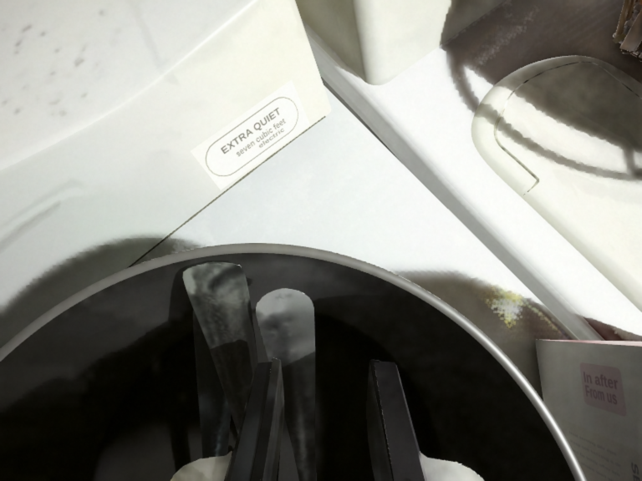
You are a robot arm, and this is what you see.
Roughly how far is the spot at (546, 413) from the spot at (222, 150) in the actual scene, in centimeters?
Approximately 19.4 cm.
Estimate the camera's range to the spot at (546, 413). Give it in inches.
Approximately 3.7 in.
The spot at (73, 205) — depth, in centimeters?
Approximately 18.1 cm.
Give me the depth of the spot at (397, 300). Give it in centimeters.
Approximately 11.1 cm.
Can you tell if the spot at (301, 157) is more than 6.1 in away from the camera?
Yes.
